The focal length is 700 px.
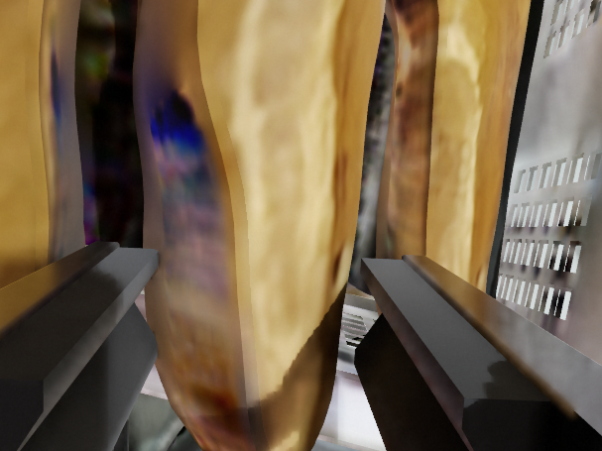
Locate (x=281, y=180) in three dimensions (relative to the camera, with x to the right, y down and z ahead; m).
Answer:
(-0.003, -0.007, 0.106)

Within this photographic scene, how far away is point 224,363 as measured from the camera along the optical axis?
110 mm

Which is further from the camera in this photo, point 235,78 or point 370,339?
point 370,339

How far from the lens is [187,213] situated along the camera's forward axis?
11.3cm

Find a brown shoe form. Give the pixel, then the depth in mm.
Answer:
(250, 397), 106 mm

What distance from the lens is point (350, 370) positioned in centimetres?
18.8

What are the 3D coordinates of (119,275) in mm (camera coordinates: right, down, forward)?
(-27, 7, 102)

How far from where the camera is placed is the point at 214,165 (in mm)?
105

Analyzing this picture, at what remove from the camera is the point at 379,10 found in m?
0.13

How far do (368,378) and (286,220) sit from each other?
29 mm

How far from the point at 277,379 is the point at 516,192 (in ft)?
0.72

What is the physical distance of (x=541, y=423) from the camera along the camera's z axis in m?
0.06

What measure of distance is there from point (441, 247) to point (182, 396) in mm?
92

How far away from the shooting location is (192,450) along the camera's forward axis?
0.31 m

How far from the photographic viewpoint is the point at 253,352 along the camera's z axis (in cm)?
10.7

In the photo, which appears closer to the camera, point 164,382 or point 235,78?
point 235,78

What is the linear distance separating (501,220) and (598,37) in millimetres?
70

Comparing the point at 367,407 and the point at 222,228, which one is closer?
the point at 222,228
